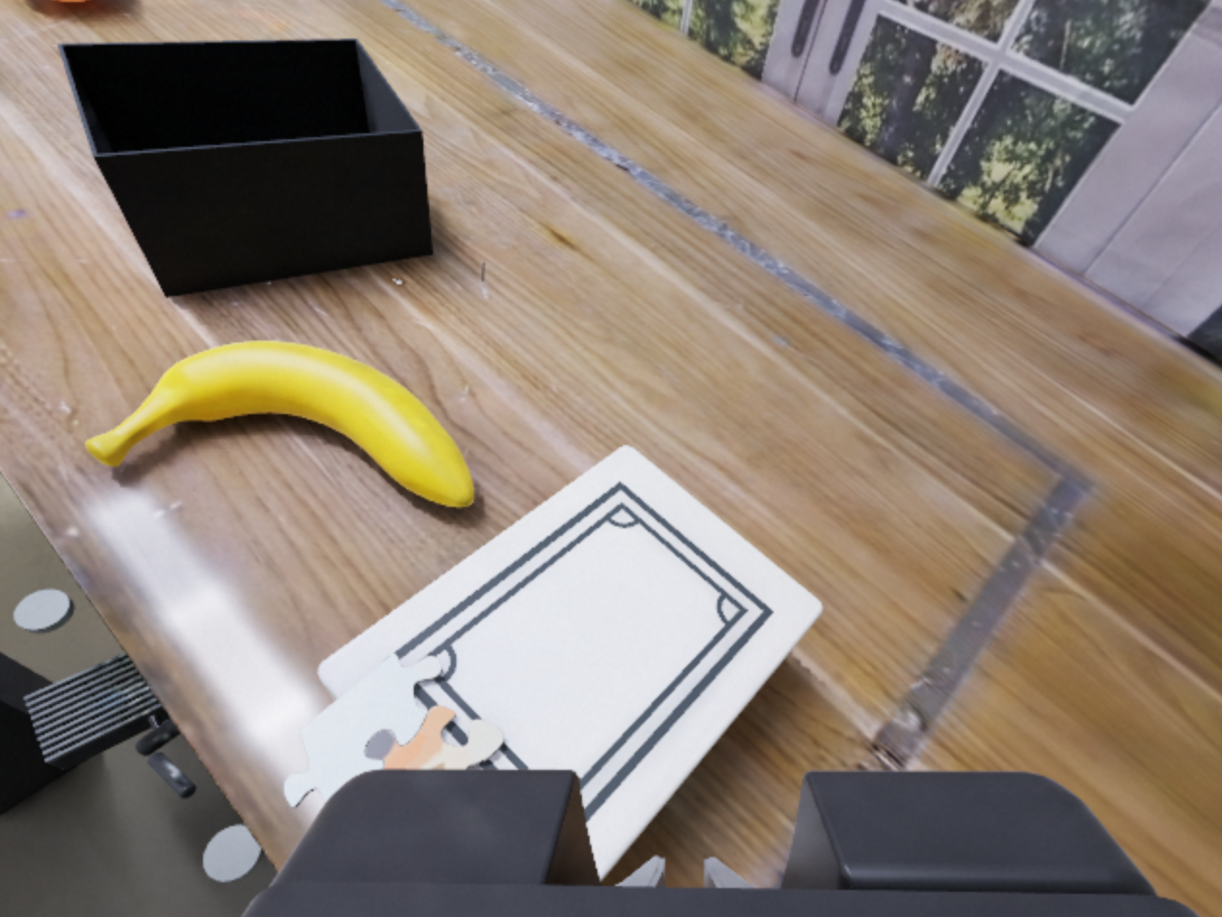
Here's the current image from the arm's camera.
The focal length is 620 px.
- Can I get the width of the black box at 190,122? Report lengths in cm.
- Just about 16 cm.
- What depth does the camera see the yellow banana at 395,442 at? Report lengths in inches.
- I'd say 12 in.
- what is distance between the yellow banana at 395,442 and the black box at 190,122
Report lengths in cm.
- I get 28 cm.
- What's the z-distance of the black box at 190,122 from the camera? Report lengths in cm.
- That's 39 cm.
